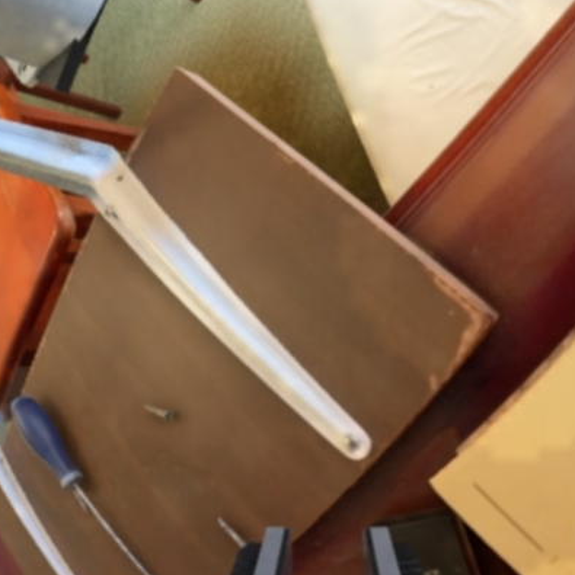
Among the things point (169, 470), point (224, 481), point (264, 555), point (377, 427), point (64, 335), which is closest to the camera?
point (264, 555)

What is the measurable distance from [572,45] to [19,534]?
1.926 ft

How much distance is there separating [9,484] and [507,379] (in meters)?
0.437

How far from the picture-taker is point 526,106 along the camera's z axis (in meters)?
0.207

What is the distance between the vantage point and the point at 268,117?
1227mm

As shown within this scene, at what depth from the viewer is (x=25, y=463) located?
405 millimetres

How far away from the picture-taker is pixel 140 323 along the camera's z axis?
311mm

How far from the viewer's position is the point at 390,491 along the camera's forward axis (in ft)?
0.823

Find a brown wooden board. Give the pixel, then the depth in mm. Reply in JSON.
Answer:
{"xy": [264, 417], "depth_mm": 265}

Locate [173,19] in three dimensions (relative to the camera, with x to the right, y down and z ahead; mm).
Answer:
(-372, -823, 1430)

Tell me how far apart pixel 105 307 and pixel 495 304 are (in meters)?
0.241

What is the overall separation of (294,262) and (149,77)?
145.6 centimetres

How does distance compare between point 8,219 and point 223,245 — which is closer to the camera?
point 223,245

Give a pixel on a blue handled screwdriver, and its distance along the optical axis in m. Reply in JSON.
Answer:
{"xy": [32, 427], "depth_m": 0.350}

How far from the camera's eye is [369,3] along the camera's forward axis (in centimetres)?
60.5

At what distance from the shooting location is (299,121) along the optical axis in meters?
1.179

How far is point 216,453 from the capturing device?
284 mm

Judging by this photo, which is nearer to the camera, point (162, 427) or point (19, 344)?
point (162, 427)

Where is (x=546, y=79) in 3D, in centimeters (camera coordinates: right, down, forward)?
(11.9, -9.3, 20.0)
